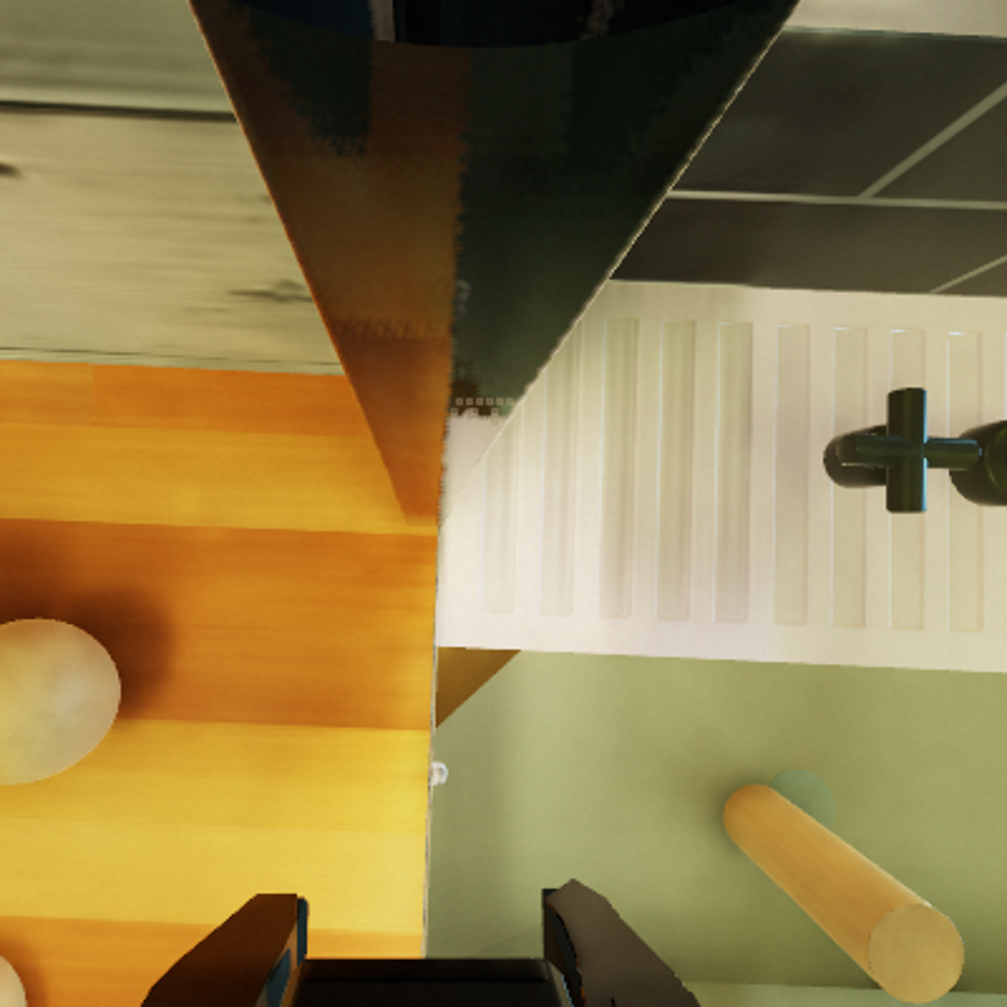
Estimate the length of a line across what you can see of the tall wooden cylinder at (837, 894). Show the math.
Physical span ≈ 2.9 cm
Endpoints: (813, 919), (872, 861)
Span in pixels = √((872 − 813)² + (919 − 861)²) = 83 px
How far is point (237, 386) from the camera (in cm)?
19.2
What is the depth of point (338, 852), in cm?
18.5
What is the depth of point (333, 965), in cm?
6.2
